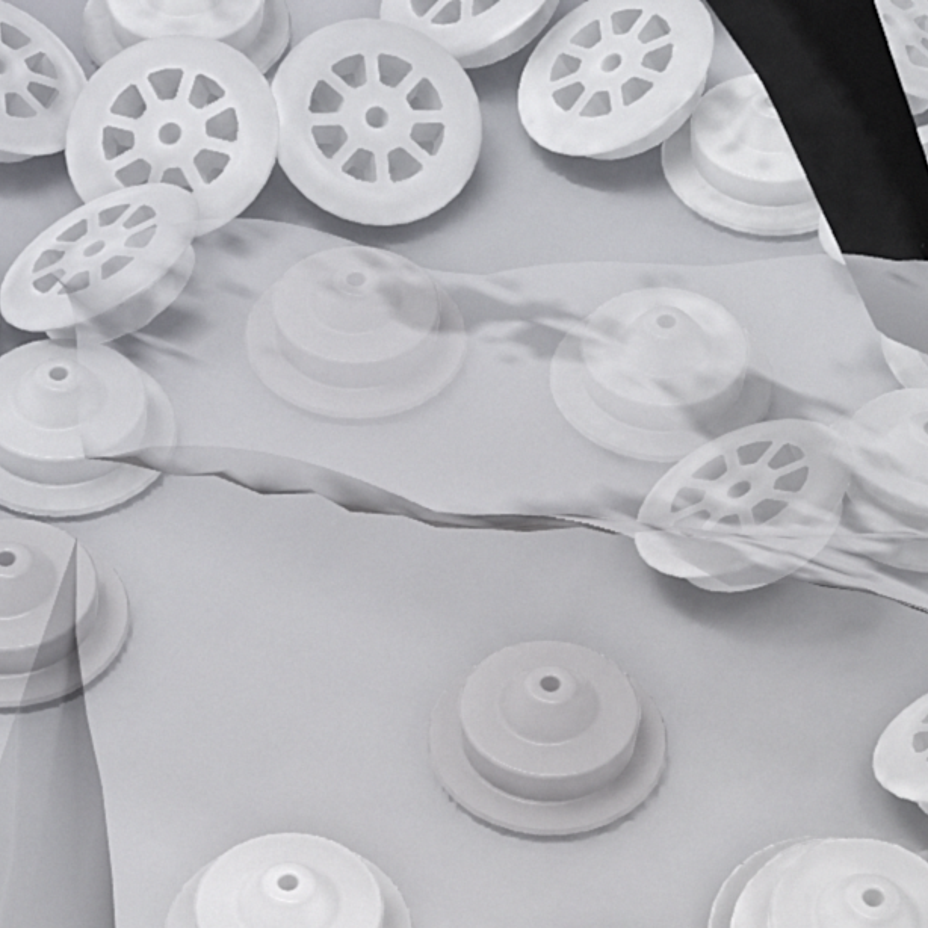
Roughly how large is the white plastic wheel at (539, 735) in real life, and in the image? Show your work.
Actual size ≈ 2.6 cm
Edges: (462, 674), (631, 809)
Size in pixels = sqrt((631 - 462)^2 + (809 - 674)^2) = 216 px
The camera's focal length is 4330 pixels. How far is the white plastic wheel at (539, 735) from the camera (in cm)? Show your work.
Distance = focal length * actual size / size in pixels = 4330 * 2.6 / 216 = 52.1 cm
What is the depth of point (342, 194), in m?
0.56
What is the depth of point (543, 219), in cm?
56.8
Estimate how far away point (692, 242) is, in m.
0.57
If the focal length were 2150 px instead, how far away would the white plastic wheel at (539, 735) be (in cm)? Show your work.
Distance = focal length * actual size / size in pixels = 2150 * 2.6 / 216 = 25.9 cm
